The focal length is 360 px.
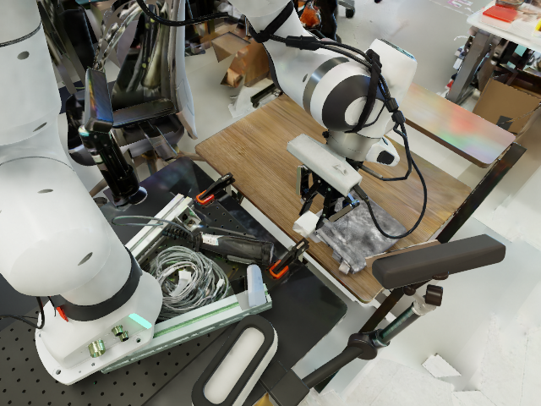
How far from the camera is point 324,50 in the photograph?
1.688 feet

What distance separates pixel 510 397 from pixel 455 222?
0.81 meters

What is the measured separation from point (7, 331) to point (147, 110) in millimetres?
767

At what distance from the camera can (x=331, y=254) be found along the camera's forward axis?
0.82 metres

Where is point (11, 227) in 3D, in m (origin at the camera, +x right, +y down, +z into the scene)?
(-0.237, 0.023, 0.327)

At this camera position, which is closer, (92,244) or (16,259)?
(16,259)

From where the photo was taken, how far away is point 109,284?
0.52m

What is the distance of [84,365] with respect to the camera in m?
0.60

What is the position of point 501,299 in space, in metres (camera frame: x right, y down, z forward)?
(0.962, 0.399, 1.487)

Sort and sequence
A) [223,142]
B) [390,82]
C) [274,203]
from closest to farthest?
[390,82] < [274,203] < [223,142]

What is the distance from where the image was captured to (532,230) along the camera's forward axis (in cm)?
168.5

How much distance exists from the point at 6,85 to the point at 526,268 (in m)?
1.89

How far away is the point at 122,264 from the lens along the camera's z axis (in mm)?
536

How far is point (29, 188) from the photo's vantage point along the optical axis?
34.9 centimetres

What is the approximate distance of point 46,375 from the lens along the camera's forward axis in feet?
2.15

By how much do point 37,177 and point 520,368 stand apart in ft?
5.39

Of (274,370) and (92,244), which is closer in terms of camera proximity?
(92,244)
